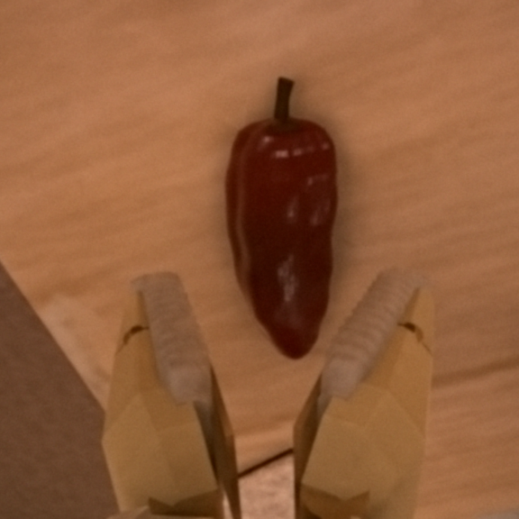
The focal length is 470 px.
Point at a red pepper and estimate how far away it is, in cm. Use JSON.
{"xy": [283, 151], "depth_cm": 19.2}
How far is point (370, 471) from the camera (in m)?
0.09
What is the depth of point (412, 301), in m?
0.14
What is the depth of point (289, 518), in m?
0.33
